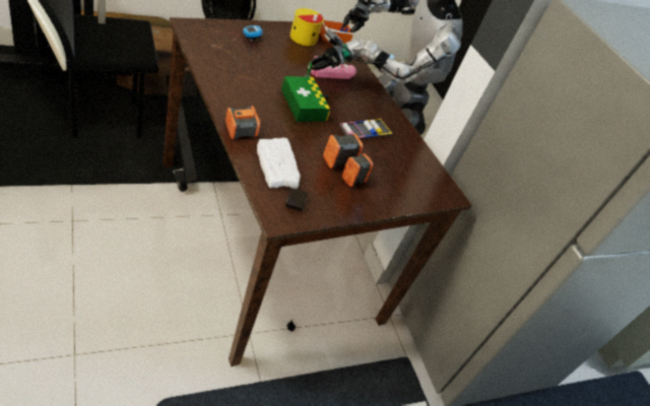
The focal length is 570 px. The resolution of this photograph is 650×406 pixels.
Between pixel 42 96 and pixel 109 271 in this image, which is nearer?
pixel 109 271

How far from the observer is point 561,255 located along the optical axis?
5.226 feet

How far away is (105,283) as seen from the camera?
2146mm

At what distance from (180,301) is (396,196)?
3.125 ft

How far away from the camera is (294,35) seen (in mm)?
2280

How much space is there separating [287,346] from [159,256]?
2.074 feet

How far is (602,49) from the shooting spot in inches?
56.21

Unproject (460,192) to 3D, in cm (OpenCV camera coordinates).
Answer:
(45.0, -3.5, 189.6)

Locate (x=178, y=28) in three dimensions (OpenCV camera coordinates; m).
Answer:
(-0.546, -0.648, 2.128)

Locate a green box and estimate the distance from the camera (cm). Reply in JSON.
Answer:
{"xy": [303, 109], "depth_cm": 189.2}

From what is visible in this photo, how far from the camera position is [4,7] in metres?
2.829

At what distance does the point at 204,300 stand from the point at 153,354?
0.952ft

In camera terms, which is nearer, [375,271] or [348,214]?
[348,214]

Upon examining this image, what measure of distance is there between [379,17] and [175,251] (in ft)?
6.620

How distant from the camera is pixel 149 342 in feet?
6.661

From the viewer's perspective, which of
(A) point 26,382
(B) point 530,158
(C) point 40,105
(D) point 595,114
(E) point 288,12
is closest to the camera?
(D) point 595,114

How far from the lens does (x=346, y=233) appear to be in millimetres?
1715

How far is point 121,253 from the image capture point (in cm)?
225.9
